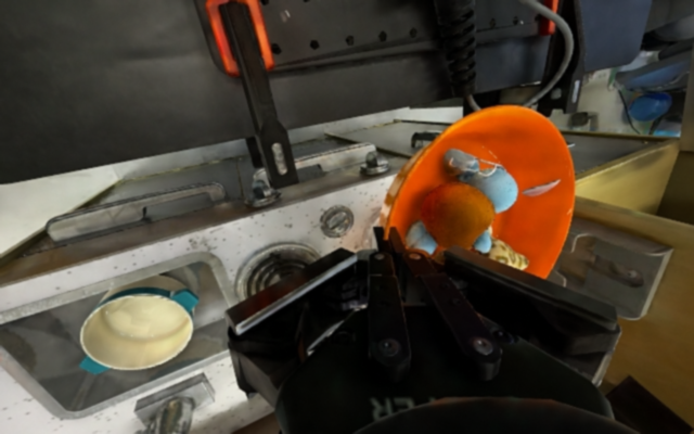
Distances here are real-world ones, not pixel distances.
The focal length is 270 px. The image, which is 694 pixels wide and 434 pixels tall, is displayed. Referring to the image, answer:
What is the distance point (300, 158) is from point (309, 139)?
0.45 m

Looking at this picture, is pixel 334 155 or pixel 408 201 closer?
pixel 408 201

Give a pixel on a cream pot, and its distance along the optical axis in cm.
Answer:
(143,331), 42.3 cm

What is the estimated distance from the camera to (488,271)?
10.8cm

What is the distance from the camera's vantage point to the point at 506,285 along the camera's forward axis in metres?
0.10

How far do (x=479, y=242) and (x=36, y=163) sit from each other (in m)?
0.27

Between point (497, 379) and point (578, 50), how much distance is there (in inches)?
10.97

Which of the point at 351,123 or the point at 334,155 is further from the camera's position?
the point at 351,123

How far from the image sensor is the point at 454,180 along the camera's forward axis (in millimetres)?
206

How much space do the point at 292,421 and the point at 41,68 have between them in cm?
20.9

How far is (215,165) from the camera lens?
2.495ft

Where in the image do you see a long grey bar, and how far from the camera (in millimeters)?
(144,207), 433 millimeters

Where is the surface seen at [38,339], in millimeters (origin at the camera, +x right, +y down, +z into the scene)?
(-392, 155, 344)

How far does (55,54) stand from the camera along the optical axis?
0.14 metres

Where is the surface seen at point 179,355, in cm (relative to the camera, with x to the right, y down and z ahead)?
(-25.9, 21.3, 41.8)

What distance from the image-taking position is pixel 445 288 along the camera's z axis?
96 mm

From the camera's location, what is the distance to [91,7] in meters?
0.14

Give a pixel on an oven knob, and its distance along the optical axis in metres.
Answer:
[374, 164], 0.452 metres

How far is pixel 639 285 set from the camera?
0.756 ft

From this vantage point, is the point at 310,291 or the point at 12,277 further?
the point at 12,277
